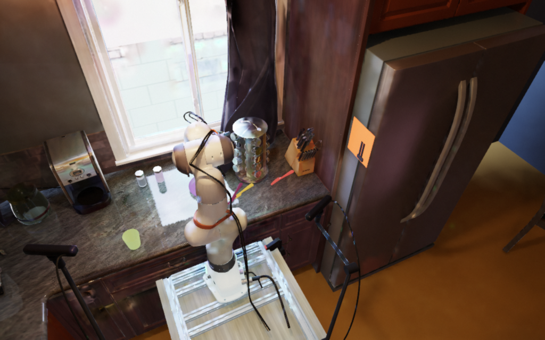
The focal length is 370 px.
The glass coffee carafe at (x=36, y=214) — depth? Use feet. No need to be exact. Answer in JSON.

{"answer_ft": 6}

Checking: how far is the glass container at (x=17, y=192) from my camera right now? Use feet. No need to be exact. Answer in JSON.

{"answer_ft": 6}

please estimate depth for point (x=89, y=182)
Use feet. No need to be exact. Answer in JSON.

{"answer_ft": 7}

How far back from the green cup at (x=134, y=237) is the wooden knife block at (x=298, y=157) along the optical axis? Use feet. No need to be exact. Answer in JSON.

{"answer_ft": 1}

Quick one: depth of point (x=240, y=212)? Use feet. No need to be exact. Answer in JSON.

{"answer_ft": 5}

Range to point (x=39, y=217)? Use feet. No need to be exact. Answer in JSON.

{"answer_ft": 6}

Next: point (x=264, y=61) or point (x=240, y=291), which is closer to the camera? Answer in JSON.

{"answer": "point (x=240, y=291)"}

